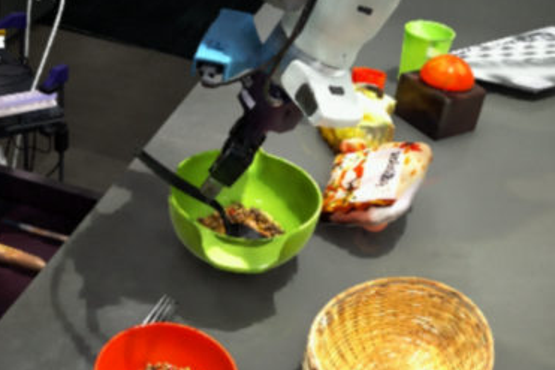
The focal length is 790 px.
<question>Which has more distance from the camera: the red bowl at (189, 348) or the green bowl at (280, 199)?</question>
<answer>the green bowl</answer>
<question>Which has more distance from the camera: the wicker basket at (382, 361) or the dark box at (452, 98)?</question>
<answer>the dark box</answer>
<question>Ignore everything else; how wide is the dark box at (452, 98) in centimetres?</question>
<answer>roughly 13.3 centimetres</answer>
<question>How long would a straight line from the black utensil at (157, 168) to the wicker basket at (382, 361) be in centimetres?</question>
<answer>roughly 33.9 centimetres</answer>
